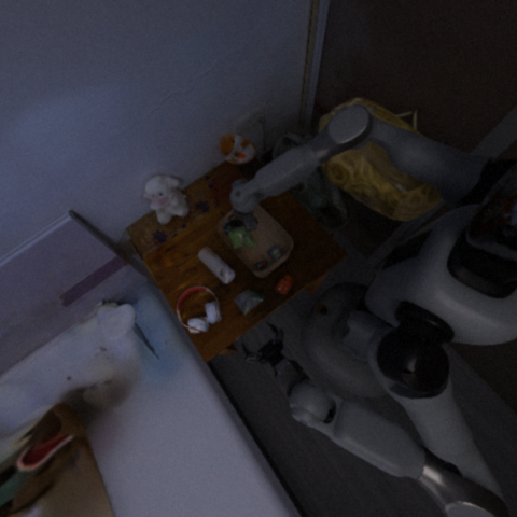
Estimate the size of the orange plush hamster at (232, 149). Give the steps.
True size ≈ 17.1 cm
Opposite edges: (219, 149), (256, 149)
Apparent size = 256 - 219 = 37 px
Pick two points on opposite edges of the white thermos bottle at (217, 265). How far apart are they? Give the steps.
True size ≈ 18.6 cm
Opposite edges: (201, 249), (231, 279)
Apparent size = √((231 - 201)² + (279 - 249)²) = 42 px
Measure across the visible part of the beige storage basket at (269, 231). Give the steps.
True size ≈ 22.4 cm
Opposite edges: (237, 255), (273, 219)
Apparent size = √((273 - 237)² + (255 - 219)²) = 51 px
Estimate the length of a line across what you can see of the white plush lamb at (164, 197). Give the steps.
True size ≈ 16.4 cm
Opposite edges: (149, 204), (180, 191)
Apparent size = √((180 - 149)² + (204 - 191)²) = 34 px
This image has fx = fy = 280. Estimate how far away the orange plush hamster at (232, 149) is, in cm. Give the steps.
Depth = focal length · true size / apparent size = 280 · 17.1 / 37 = 129.4 cm
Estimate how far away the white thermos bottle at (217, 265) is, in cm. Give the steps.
Depth = focal length · true size / apparent size = 280 · 18.6 / 42 = 124.0 cm
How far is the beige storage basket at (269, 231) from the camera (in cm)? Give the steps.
Depth = focal length · true size / apparent size = 280 · 22.4 / 51 = 123.0 cm
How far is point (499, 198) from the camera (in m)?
0.363
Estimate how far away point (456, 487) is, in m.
0.550
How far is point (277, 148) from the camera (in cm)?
139.1
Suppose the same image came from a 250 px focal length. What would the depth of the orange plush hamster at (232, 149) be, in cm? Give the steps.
Depth = focal length · true size / apparent size = 250 · 17.1 / 37 = 115.5 cm
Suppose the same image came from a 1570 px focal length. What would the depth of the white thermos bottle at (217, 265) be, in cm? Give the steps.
Depth = focal length · true size / apparent size = 1570 · 18.6 / 42 = 695.3 cm
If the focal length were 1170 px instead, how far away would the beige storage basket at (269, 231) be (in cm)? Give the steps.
Depth = focal length · true size / apparent size = 1170 · 22.4 / 51 = 513.9 cm
